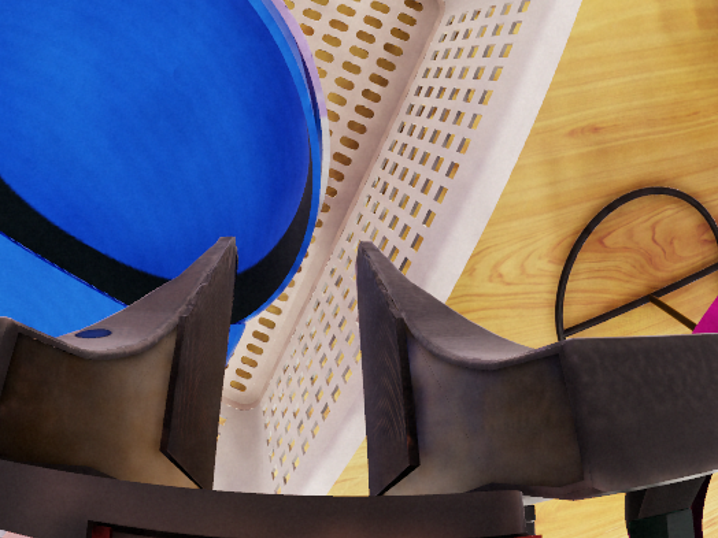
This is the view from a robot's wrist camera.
**how much deeper in the frame is the black wire hat stand at <565, 275> than the spot at <270, 285>
Give it in cm. Just the number.**
10.5

**Find the distance between the spot at <303, 390> and the camera. Give it in cm. Just the number.**
24.5

**The spot at <599, 26> and the spot at <714, 481>: which one is nearer to the camera?**
spot at <599, 26>

**The spot at <203, 311> is it farther from camera than the spot at <315, 488>? (yes/no)**
No

**Need depth of the spot at <69, 166> from the camera. Give it in cm. Just the number.**
23.3

**Calculate the distance from the spot at <69, 166> to the black wire hat stand at <565, 275>. Give it in cm. Just the number.**
29.2

